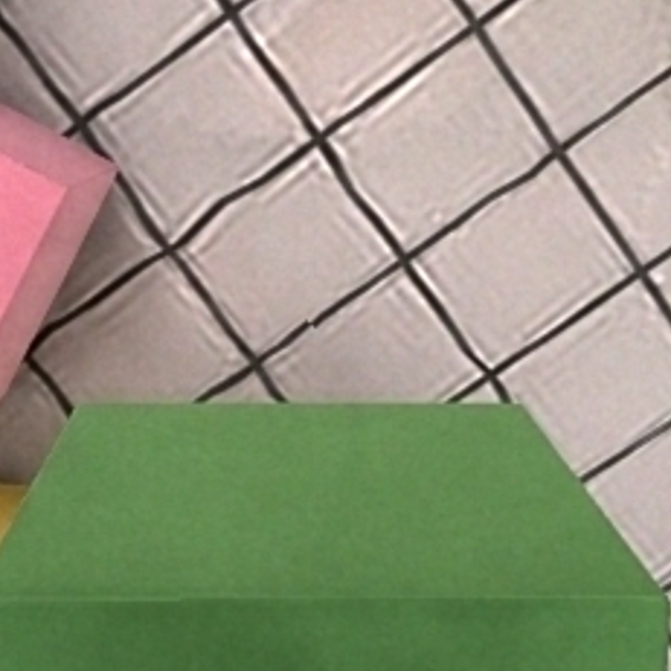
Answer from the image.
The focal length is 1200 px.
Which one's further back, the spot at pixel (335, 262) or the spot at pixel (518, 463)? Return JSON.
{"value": "spot at pixel (335, 262)"}
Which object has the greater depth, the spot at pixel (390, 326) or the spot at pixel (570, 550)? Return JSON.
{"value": "spot at pixel (390, 326)"}
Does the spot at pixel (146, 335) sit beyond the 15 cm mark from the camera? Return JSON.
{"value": true}
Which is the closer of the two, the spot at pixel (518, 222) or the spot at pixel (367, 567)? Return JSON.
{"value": "spot at pixel (367, 567)"}
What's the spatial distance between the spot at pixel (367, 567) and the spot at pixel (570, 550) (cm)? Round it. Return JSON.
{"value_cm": 2}
